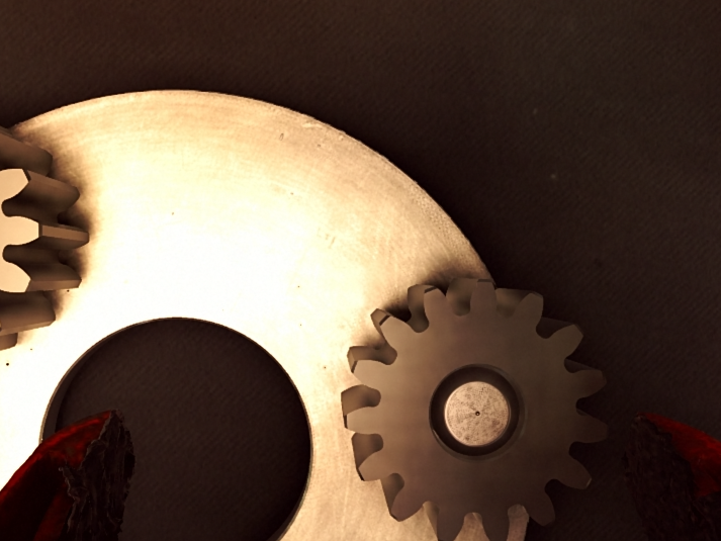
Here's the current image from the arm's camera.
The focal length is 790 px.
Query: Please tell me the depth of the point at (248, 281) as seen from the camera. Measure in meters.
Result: ~0.149 m
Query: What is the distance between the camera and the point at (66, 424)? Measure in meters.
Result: ~0.155 m
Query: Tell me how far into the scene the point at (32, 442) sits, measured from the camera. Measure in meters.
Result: ~0.147 m
